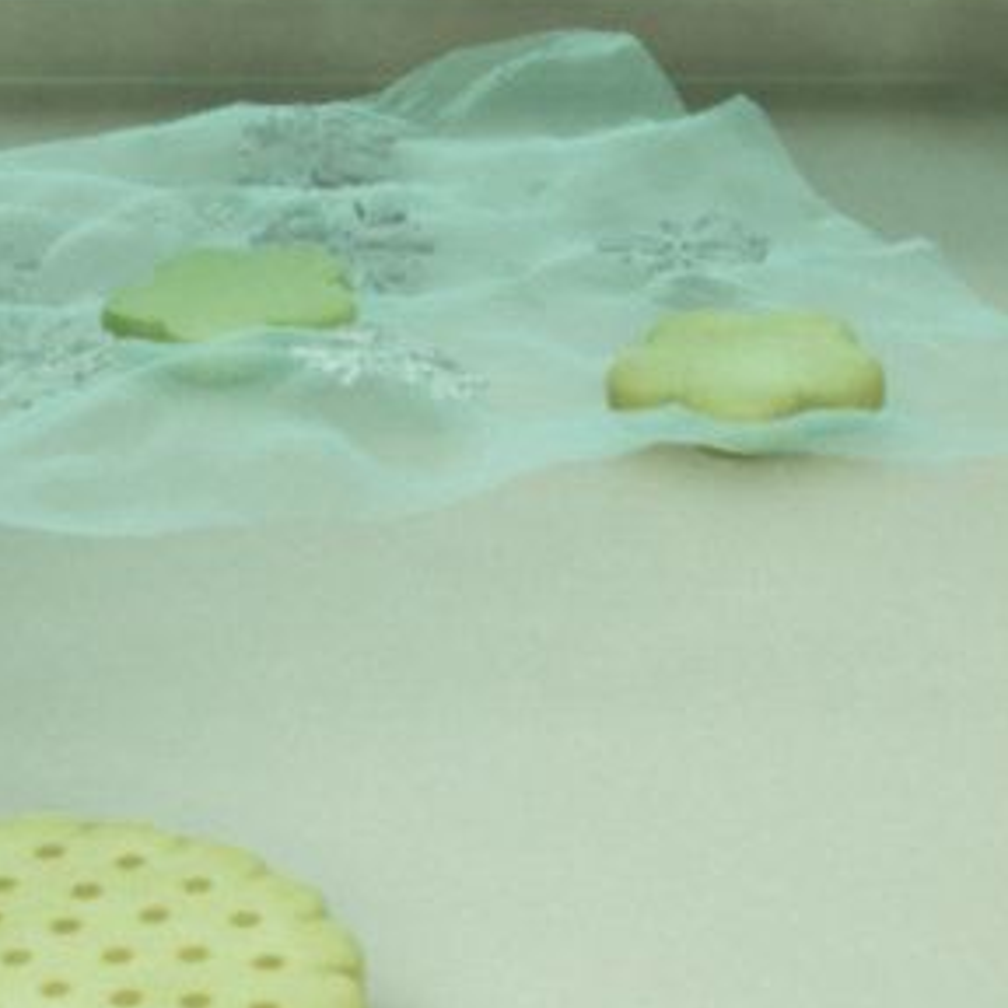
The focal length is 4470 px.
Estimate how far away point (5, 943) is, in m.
0.266
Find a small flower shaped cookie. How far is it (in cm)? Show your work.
Location: (810, 348)
Edges: (613, 365), (881, 365)
Size in the image = 881 − 613 = 268 px
Real size ≈ 2.1 cm
Distance from the camera = focal length × real size ÷ size in the image = 4470 × 2.1 ÷ 268 = 35.0 cm
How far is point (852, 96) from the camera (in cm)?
42.1
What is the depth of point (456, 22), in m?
0.430
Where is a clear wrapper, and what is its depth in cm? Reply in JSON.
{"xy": [435, 222], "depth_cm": 39.1}
